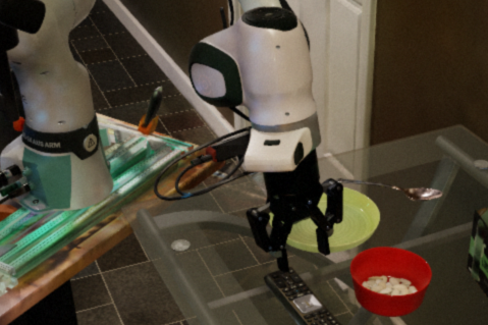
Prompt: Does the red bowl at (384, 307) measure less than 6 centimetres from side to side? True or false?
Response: false

